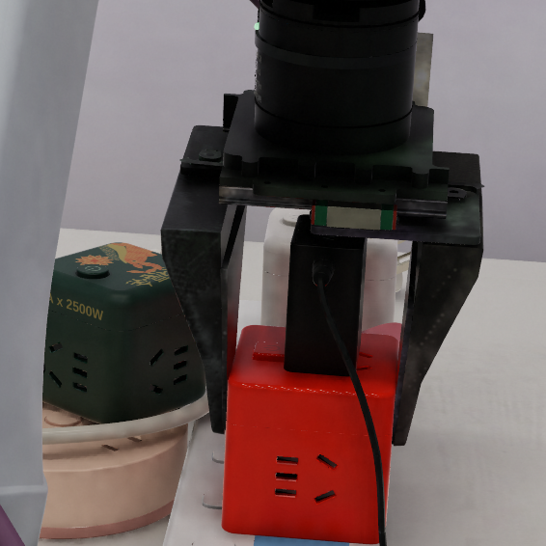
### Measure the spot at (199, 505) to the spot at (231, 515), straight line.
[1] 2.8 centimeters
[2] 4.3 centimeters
1

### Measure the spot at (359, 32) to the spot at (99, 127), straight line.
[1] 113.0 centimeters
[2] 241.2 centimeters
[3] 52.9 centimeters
3

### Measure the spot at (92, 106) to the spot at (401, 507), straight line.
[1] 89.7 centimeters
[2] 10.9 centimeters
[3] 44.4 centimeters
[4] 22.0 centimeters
3

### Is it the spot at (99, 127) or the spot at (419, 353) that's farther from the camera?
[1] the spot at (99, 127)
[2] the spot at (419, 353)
1

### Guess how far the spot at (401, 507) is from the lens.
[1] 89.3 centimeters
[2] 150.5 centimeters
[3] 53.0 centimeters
1

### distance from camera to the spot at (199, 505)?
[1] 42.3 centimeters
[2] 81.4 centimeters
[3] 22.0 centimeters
2

